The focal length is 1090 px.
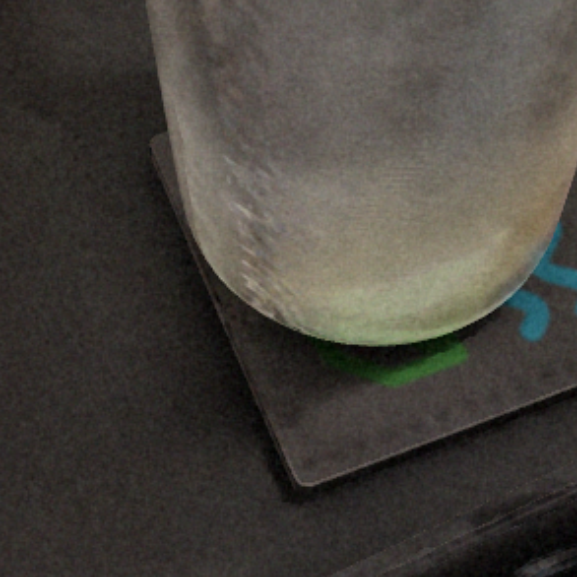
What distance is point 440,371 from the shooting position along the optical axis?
20.2cm

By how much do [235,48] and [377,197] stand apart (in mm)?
32

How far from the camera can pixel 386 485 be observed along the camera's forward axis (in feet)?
0.643

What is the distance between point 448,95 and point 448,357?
0.072 m

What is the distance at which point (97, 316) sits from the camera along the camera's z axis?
0.706ft

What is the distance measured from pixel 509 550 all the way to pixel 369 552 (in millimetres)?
40

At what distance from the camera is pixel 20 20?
25.9cm

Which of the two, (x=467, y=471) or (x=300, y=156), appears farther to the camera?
(x=467, y=471)

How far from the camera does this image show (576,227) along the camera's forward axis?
0.219 metres

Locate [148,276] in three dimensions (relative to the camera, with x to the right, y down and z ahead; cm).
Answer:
(-2.8, -0.2, 22.0)

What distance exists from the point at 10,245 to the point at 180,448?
0.059 meters

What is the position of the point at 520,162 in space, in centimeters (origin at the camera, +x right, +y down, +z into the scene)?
(3.5, -1.9, 16.3)

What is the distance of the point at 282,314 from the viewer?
0.647ft

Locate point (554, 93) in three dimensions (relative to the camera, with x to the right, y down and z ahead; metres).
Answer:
(0.037, -0.027, 0.153)

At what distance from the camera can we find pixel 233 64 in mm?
148

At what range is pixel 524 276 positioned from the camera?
201 mm

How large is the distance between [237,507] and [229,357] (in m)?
0.030

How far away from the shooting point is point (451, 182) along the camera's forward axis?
0.159m

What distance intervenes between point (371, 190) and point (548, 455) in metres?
0.069
